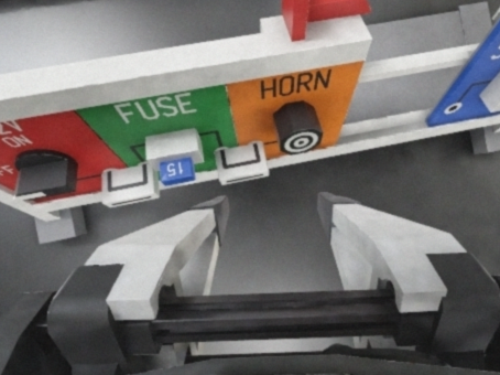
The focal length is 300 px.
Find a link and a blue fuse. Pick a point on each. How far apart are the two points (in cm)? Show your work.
Link: pixel (243, 156), depth ≈ 21.4 cm
Blue fuse: pixel (178, 165), depth ≈ 18.3 cm
Offset across the image ≈ 3.8 cm
Depth offset = 21.4 − 18.3 = 3.1 cm
Straight-line distance = √(offset across the image² + depth offset²) = √(3.8² + 3.1²) = 4.9 cm
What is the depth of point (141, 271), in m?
0.082
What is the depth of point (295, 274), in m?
0.288
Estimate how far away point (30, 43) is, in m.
0.273
